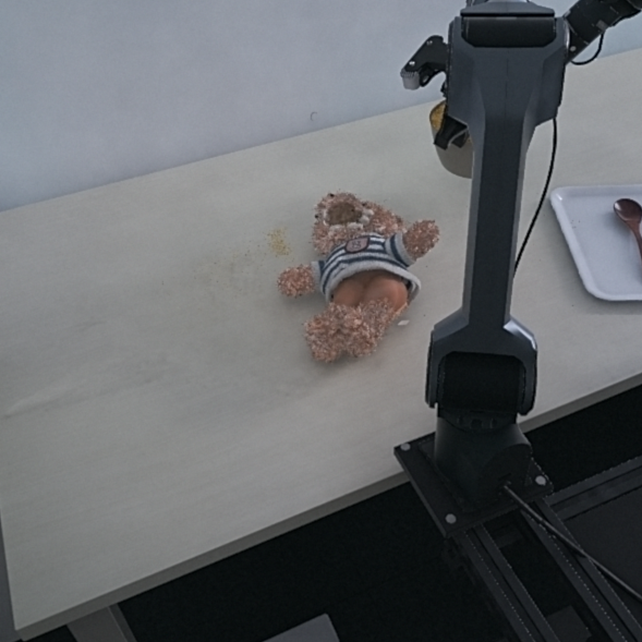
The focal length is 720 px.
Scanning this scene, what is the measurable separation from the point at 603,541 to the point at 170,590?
3.355ft

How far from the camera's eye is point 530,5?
627 millimetres

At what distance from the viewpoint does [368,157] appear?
125.0 cm

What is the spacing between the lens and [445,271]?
40.33 inches

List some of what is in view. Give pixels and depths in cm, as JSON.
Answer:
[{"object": "brown wooden spoon", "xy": [631, 207], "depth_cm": 109.6}, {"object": "brown teddy bear", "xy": [375, 254], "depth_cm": 92.0}]

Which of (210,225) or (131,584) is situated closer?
(131,584)

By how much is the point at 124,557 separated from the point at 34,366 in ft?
1.025

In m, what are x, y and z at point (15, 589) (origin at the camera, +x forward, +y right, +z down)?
(0.710, -0.297, 0.261)

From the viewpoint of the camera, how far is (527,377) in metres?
0.634

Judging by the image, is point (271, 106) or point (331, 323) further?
point (271, 106)

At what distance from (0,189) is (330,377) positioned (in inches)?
25.49

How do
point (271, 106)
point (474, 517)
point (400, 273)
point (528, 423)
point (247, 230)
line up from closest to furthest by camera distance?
1. point (474, 517)
2. point (528, 423)
3. point (400, 273)
4. point (247, 230)
5. point (271, 106)

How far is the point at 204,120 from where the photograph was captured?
1.221 m

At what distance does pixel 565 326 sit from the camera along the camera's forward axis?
93.7 centimetres

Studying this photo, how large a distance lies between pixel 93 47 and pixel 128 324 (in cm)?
43.0

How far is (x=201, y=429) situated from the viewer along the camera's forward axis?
33.07 inches

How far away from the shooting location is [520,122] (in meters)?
0.563

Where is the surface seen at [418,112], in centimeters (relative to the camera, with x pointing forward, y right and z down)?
(135.6, 18.3, -39.1)
